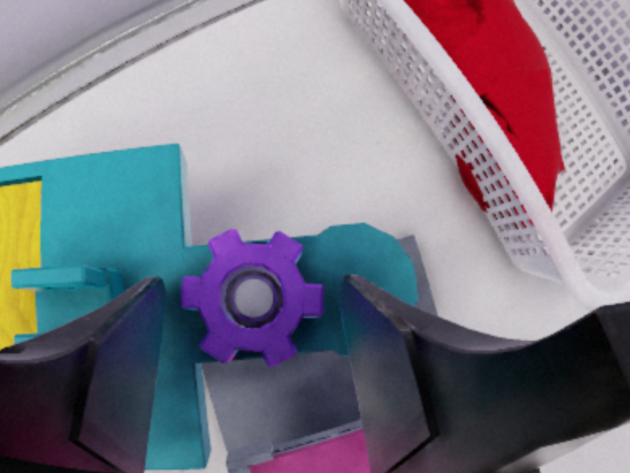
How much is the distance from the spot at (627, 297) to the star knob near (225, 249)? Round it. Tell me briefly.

Around 10 inches.

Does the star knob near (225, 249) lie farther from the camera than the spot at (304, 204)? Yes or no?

no

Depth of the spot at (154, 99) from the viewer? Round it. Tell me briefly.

Roughly 12 inches.

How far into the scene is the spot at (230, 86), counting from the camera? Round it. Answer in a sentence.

It's about 13 inches away.

